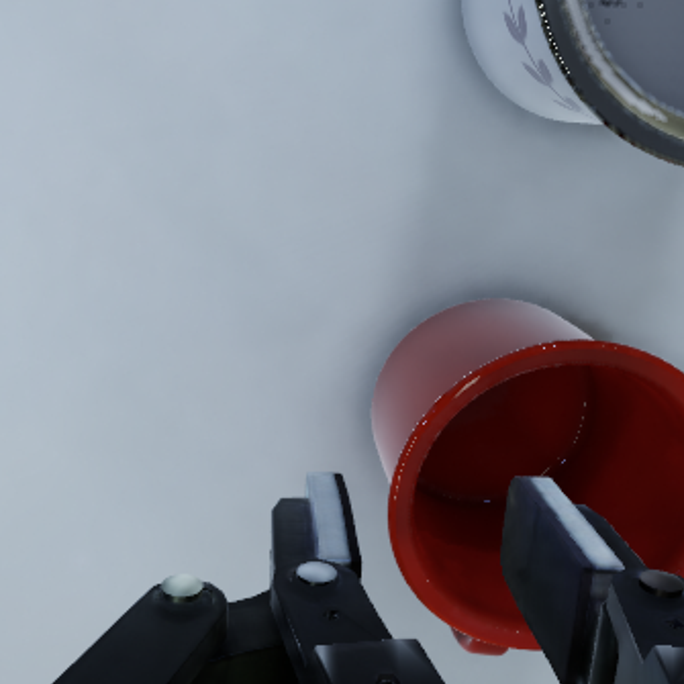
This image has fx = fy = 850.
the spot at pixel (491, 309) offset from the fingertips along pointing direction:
117 millimetres
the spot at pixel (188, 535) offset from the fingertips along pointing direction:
139 millimetres
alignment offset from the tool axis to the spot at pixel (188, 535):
left 57 millimetres, down 77 millimetres
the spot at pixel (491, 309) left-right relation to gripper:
right
